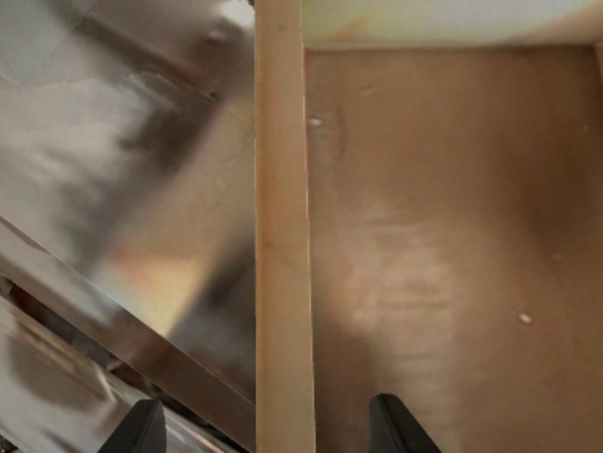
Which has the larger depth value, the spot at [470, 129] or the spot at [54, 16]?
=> The spot at [470, 129]
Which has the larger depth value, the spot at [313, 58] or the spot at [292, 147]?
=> The spot at [313, 58]
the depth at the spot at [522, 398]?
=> ~14.6 cm
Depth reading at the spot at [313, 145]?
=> ~16.1 cm
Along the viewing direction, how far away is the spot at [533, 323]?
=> ~15.2 cm
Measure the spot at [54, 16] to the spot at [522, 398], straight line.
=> ~19.7 cm
